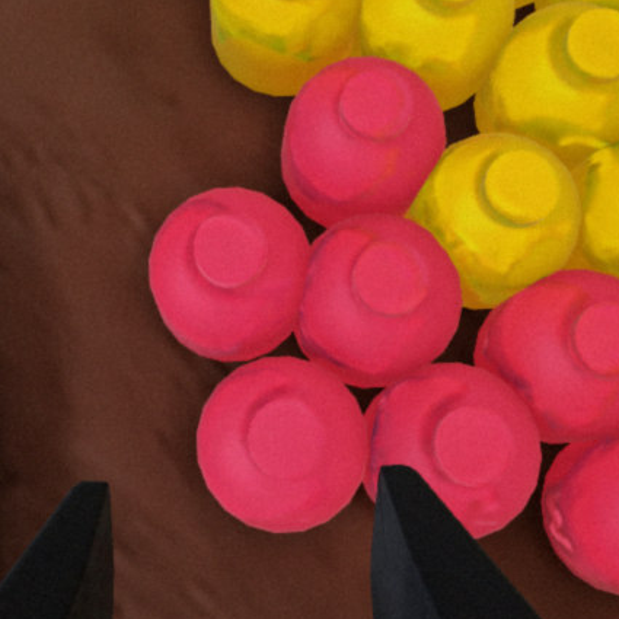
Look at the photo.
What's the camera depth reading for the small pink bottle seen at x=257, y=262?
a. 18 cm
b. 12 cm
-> a
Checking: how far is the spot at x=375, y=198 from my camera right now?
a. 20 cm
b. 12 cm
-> a
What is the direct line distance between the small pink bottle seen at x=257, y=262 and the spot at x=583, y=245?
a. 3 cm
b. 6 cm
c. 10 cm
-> b
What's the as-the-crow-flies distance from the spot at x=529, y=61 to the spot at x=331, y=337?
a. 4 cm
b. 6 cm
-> b
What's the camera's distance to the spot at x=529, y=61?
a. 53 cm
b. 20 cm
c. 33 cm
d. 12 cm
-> b
